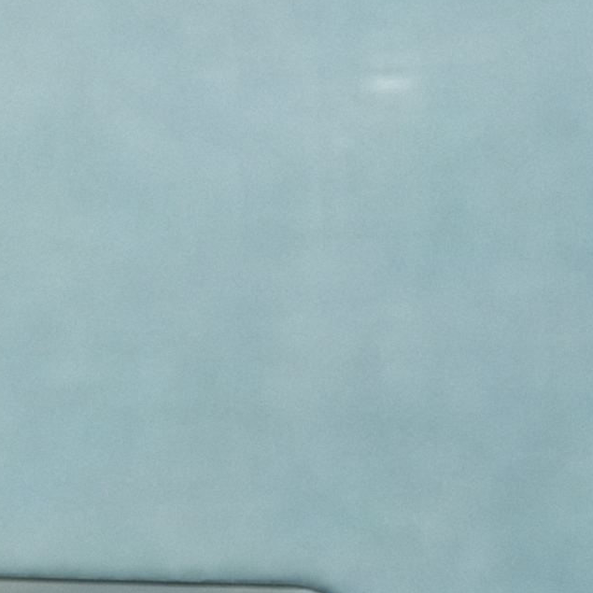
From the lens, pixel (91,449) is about 12.7 inches away.
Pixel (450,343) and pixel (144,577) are 3.5 inches apart.
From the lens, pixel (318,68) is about 12.2 inches away.
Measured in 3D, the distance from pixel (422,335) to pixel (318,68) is 2.5 inches.
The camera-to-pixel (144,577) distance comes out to 13.0 inches.
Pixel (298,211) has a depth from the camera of 12.4 inches.
